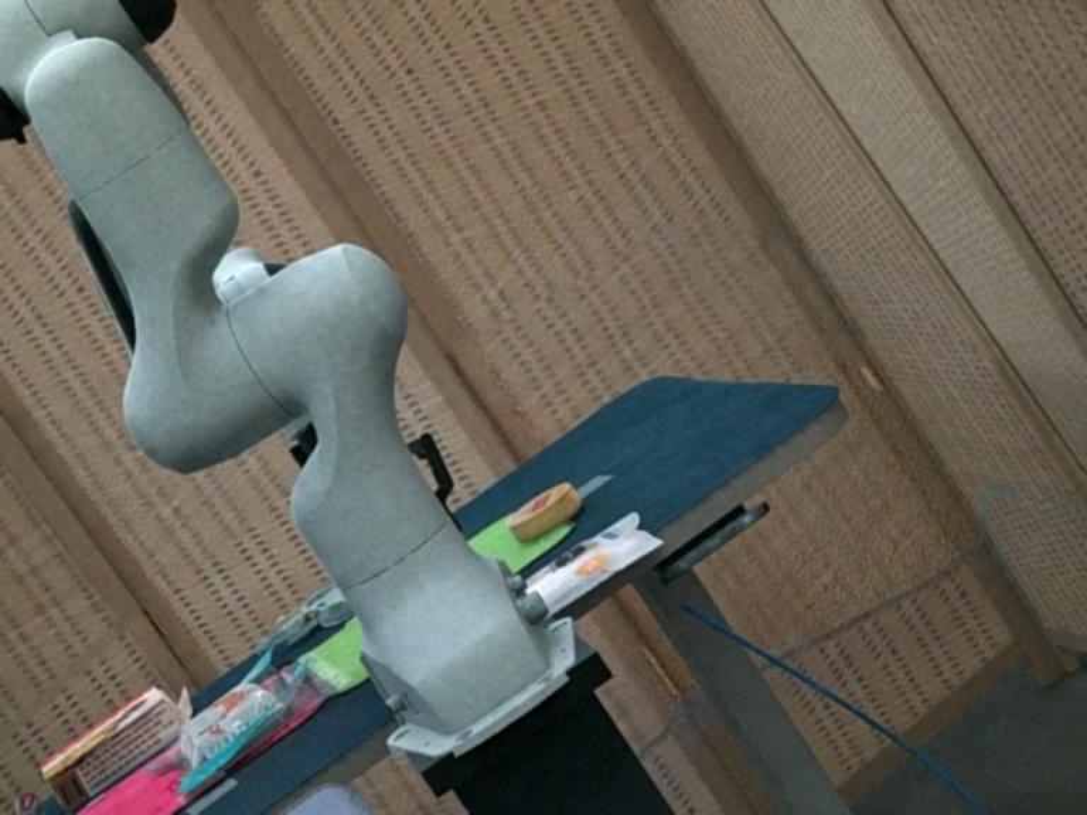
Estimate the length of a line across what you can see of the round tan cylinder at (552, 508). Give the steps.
True size ≈ 7.8 cm
Endpoints: (512, 535), (577, 492)
Size in the image = √((577 − 512)² + (535 − 492)²) = 78 px
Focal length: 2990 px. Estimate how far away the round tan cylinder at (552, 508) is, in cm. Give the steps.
Depth = focal length × true size ÷ size in the image = 2990 × 7.8 ÷ 78 = 299.0 cm
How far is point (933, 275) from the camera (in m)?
3.53
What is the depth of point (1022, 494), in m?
3.78
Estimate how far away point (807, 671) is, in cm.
393.8
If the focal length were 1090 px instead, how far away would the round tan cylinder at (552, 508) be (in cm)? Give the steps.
Depth = focal length × true size ÷ size in the image = 1090 × 7.8 ÷ 78 = 109.0 cm
